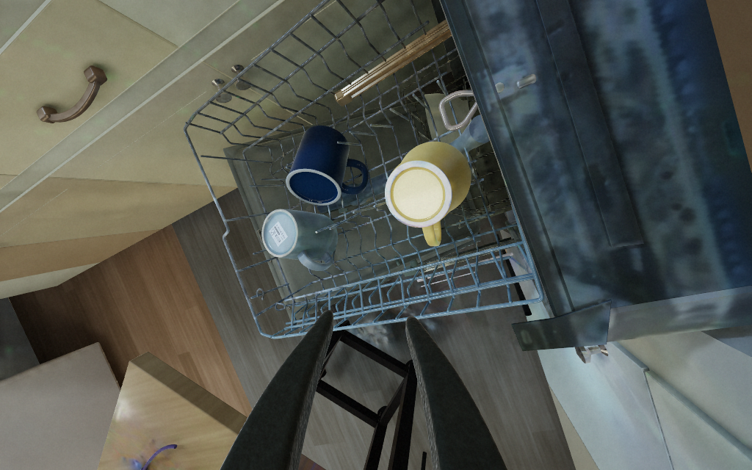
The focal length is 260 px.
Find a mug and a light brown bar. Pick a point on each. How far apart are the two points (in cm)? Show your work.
Mug: pixel (299, 243), depth ≈ 39.1 cm
Light brown bar: pixel (373, 77), depth ≈ 39.8 cm
Difference in the image plane ≈ 27.5 cm
Depth difference = 39.8 − 39.1 = 0.7 cm
Straight-line distance = √(difference in the image plane² + depth difference²) = √(27.5² + 0.7²) = 27.5 cm
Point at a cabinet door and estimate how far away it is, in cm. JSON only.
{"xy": [20, 225], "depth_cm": 68.0}
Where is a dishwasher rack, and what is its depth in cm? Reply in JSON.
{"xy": [477, 135], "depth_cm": 33.4}
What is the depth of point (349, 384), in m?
1.207
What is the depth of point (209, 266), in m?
1.297
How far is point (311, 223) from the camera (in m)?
0.412
